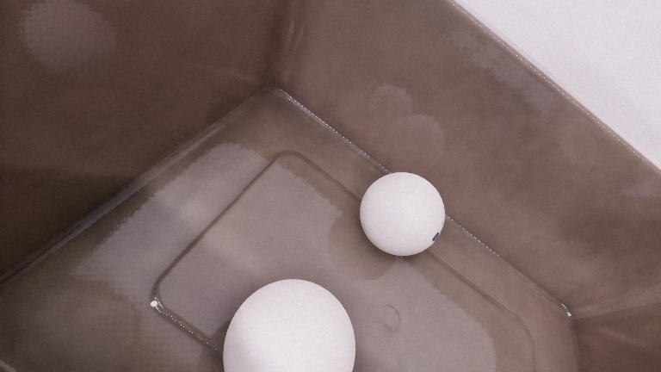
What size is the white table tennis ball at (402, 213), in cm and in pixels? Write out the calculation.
Physical span: about 3.8 cm
Edge pixels: (372, 184), (432, 243)
Span in pixels = sqrt((432 - 372)^2 + (243 - 184)^2) = 84 px
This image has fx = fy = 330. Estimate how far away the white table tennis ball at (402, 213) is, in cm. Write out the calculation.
Distance = focal length * physical span / span in pixels = 330 * 3.8 / 84 = 14.9 cm
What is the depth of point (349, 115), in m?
0.194
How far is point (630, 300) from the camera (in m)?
0.189
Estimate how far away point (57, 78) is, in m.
0.082
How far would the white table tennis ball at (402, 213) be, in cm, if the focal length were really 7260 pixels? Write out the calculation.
Distance = focal length * physical span / span in pixels = 7260 * 3.8 / 84 = 328.4 cm
